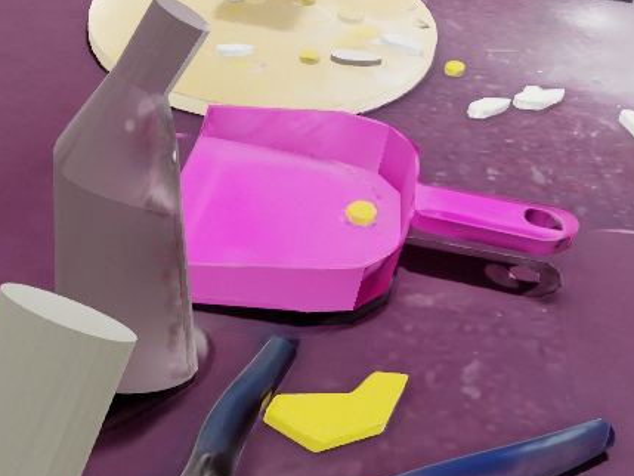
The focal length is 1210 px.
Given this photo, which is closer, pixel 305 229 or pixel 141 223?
pixel 141 223

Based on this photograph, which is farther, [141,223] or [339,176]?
[339,176]

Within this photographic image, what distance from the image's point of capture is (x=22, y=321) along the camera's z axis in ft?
0.520

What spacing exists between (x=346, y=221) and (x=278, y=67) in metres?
0.138

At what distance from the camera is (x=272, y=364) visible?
0.486 m

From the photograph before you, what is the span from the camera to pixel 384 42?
713mm

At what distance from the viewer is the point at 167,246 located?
433mm

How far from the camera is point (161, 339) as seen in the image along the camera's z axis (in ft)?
1.506

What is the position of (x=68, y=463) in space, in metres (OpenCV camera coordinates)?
(-0.034, 0.031, 0.162)

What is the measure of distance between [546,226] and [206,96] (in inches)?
7.82

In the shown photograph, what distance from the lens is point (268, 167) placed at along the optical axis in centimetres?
61.2

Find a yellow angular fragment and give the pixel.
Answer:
[297, 413]

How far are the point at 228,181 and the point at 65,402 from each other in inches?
17.41

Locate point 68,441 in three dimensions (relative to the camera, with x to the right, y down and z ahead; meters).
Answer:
(-0.034, 0.027, 0.161)

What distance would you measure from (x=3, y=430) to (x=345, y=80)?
533 millimetres

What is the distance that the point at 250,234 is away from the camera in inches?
22.24

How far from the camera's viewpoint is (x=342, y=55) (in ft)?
2.265

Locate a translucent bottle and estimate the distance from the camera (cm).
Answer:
(133,262), 43.3 cm

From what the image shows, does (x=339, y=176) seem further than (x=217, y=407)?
Yes

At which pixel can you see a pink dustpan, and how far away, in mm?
(294, 163), 617 mm
